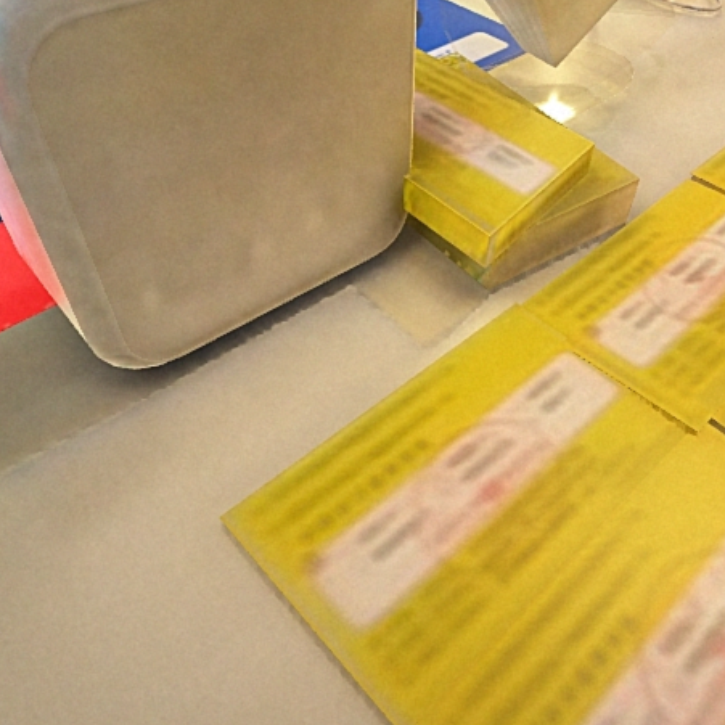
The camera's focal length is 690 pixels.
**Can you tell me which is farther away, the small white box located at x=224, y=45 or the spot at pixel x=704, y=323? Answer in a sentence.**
Depth comparison of the small white box located at x=224, y=45 and the spot at pixel x=704, y=323: the farther is the spot at pixel x=704, y=323.

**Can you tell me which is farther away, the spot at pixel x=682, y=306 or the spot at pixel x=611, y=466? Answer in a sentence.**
Depth comparison of the spot at pixel x=682, y=306 and the spot at pixel x=611, y=466: the farther is the spot at pixel x=682, y=306.

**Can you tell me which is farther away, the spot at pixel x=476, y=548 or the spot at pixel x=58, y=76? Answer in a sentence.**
Depth comparison of the spot at pixel x=476, y=548 and the spot at pixel x=58, y=76: the farther is the spot at pixel x=476, y=548.

